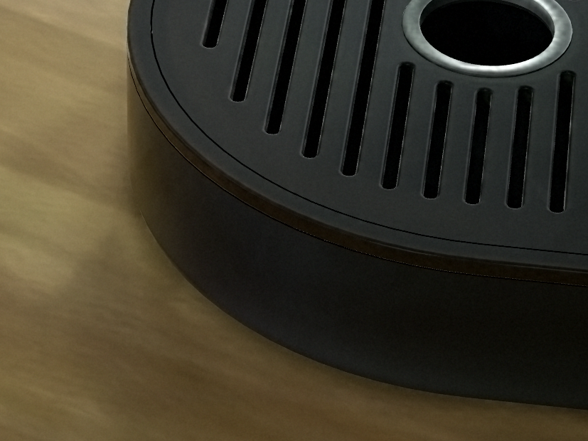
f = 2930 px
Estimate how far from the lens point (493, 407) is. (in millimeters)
roughly 456 mm
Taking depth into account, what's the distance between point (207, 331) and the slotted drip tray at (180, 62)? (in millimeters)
roughly 44 mm
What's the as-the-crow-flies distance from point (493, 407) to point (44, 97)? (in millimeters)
roughly 107 mm
